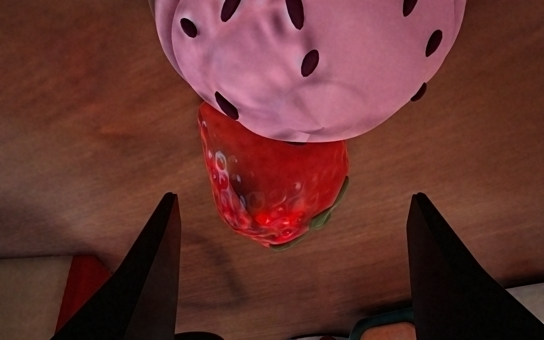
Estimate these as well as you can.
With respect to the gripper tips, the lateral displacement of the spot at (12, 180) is 98 mm left.
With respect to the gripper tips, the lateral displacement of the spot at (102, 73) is 51 mm left.
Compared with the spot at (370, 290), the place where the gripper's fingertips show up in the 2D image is higher.
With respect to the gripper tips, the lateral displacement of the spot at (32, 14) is 61 mm left.
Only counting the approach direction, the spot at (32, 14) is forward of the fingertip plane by 13 mm.
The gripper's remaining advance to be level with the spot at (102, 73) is 20 mm.
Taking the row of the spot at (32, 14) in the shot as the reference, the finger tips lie below it.
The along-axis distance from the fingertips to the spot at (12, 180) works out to 39 mm.
